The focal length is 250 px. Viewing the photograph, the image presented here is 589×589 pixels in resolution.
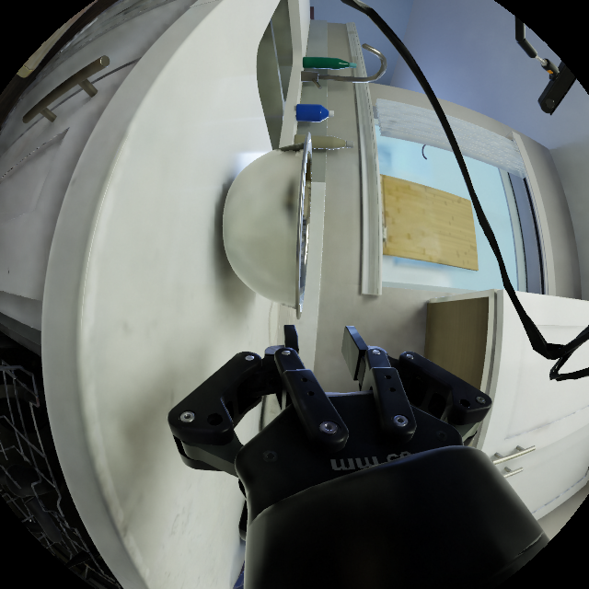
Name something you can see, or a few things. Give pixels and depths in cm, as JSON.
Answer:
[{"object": "bamboo board", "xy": [436, 231], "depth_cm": 75.1}, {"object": "silver bowl", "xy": [249, 224], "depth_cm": 18.4}, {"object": "olive-brown bottle", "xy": [326, 144], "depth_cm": 69.6}]

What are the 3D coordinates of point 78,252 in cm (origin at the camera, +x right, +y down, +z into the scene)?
(-9.0, -1.8, 7.3)

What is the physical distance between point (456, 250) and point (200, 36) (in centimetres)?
92.8

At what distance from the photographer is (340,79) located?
71.7cm

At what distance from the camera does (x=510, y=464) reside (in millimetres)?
317

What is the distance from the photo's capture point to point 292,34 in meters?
0.574

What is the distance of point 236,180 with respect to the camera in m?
0.204

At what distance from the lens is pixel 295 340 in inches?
5.60

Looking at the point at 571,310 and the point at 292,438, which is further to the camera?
the point at 571,310

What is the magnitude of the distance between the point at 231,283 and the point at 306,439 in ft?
0.705

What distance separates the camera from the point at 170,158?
0.119 meters

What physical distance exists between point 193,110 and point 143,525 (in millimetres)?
277

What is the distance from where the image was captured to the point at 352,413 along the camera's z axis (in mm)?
84

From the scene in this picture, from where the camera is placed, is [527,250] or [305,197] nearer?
[305,197]

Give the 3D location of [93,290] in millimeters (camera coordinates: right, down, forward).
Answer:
(-84, -2, 78)

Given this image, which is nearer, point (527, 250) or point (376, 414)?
point (376, 414)

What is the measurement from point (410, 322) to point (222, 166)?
68.4cm

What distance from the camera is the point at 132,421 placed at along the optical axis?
10.0 cm
